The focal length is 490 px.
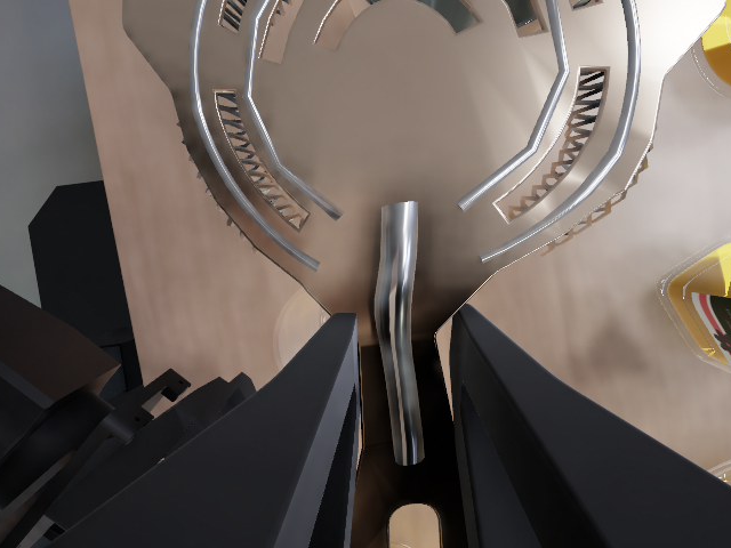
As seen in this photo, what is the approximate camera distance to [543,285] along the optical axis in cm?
29.8

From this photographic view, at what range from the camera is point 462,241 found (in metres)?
0.079

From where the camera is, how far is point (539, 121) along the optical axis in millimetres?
77

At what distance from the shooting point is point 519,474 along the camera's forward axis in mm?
50

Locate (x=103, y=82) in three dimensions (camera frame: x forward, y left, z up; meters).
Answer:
(0.308, 0.159, 0.117)

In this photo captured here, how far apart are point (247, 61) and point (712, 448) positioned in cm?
35.0

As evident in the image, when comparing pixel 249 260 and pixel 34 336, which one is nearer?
pixel 34 336

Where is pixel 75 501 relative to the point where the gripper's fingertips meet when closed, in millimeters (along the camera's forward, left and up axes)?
(108, 122, -80)

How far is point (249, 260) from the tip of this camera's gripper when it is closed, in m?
0.231

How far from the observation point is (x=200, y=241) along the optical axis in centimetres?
31.1

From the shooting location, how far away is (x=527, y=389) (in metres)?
0.054

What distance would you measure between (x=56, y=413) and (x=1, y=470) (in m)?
0.027

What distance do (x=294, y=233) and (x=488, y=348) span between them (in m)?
0.037

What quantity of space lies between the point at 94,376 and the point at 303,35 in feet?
0.687

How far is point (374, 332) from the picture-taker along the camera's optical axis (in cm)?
8.3

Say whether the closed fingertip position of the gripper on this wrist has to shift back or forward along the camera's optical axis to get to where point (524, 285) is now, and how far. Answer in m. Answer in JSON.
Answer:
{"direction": "forward", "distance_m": 0.205}

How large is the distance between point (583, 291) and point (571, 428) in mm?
275

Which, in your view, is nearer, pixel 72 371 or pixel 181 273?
pixel 72 371

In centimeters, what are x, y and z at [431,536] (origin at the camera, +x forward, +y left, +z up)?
(31.4, -4.2, -16.8)

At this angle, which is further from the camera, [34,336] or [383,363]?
[34,336]

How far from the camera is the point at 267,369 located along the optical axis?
31.4 centimetres

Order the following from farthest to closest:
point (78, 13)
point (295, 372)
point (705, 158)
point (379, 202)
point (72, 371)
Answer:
point (78, 13) > point (705, 158) > point (72, 371) > point (379, 202) > point (295, 372)

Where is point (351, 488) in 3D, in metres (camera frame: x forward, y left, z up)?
(0.077, 0.002, -0.034)

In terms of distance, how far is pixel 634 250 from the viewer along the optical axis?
0.292m

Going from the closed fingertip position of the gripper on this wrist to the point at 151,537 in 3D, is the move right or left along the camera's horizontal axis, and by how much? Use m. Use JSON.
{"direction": "left", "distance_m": 0.022}

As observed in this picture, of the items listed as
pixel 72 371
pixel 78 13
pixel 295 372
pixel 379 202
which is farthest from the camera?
pixel 78 13

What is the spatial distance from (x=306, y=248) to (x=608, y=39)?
59 mm
